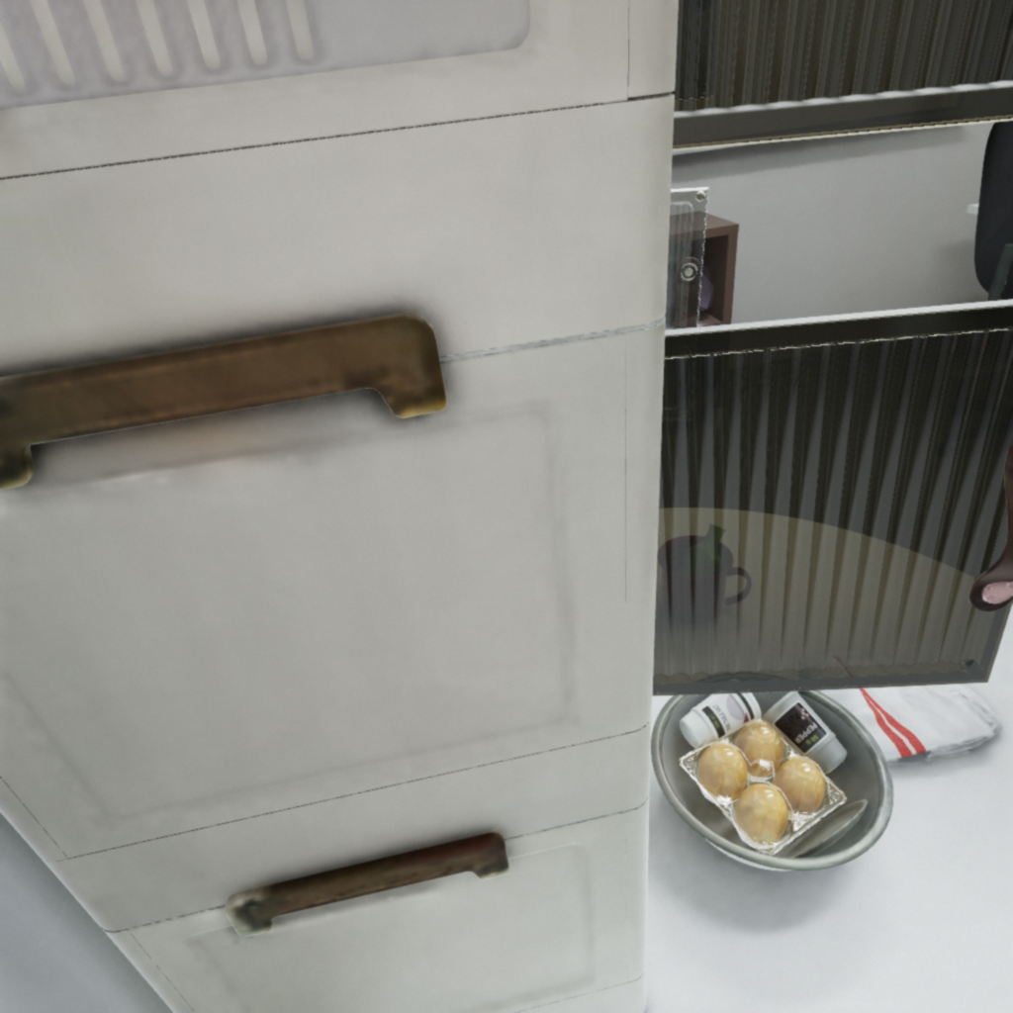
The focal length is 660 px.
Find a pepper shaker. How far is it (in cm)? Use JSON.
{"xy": [806, 726], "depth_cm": 61.0}
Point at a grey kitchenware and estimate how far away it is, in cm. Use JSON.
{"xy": [840, 825], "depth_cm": 57.4}
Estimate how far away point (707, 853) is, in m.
0.603
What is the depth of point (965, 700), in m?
0.684
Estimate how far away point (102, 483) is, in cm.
21.1
